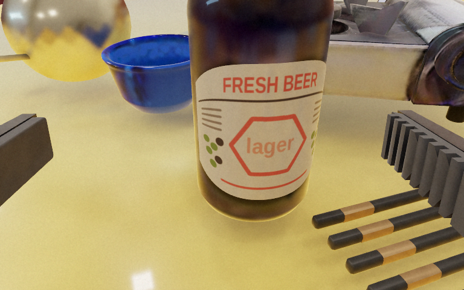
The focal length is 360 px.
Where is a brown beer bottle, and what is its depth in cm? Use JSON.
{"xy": [264, 100], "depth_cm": 17.0}
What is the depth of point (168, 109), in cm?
33.2
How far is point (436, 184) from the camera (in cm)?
7.2
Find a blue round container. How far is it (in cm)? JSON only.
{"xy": [167, 83], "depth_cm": 31.0}
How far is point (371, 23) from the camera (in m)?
0.309
